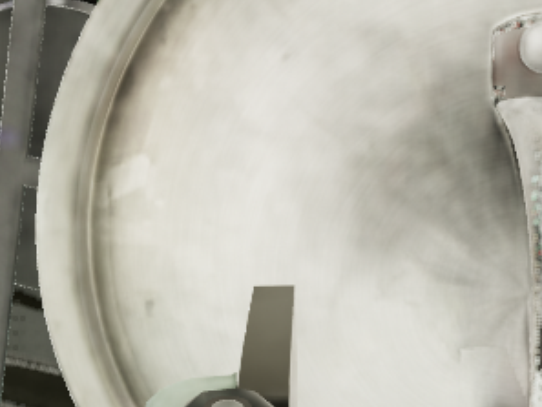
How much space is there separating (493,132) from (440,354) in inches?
1.81

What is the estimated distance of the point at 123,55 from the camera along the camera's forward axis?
0.190 metres

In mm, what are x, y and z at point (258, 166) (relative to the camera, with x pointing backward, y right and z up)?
(-191, -2, 7)

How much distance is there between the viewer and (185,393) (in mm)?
131

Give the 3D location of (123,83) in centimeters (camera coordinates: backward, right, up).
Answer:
(-19.6, -2.9, 2.4)

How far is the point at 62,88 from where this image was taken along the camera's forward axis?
18.9cm

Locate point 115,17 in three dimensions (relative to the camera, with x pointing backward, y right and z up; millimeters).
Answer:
(-184, -29, 34)

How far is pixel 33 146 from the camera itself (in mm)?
351

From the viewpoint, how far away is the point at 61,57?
34.3 centimetres

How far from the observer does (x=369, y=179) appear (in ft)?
0.610

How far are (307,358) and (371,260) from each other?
1.03 inches

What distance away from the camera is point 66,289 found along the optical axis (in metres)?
0.203

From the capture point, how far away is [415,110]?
0.182 metres

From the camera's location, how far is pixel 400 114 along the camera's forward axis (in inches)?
7.18
